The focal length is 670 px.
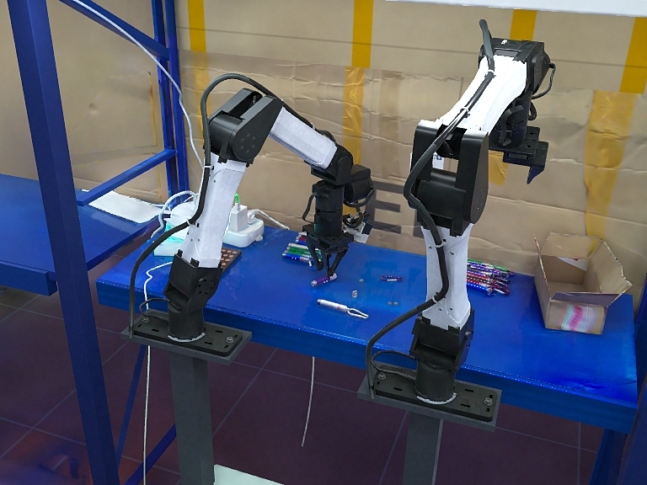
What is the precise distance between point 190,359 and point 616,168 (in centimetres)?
92.4

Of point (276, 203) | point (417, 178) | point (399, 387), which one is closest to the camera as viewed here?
point (417, 178)

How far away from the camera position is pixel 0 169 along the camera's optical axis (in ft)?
6.48

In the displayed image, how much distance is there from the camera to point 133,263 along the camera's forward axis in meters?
1.50

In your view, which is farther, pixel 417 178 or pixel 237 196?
pixel 237 196

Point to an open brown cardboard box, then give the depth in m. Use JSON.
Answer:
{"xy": [562, 264], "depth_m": 1.441}

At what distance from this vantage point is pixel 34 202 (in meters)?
1.79

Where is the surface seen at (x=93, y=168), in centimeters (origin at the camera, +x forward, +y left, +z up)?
(184.9, 63.8, 20.5)

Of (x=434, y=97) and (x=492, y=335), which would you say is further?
(x=434, y=97)

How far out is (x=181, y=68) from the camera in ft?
5.26

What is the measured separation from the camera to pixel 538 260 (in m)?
1.44

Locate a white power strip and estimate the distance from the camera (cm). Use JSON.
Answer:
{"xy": [243, 237], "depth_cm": 156.9}

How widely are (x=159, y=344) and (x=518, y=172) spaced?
2.676ft

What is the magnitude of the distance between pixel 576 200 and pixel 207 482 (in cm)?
97.4

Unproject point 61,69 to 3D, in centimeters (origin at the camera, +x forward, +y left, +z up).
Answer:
(174.8, 68.7, 45.5)

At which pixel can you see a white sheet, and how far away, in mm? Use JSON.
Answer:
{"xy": [138, 213], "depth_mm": 1691}

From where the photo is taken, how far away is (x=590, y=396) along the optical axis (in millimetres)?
1121

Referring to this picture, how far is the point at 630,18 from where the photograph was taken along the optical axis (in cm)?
123.4

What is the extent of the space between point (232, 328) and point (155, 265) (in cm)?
33.5

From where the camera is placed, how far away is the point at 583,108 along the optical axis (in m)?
1.32
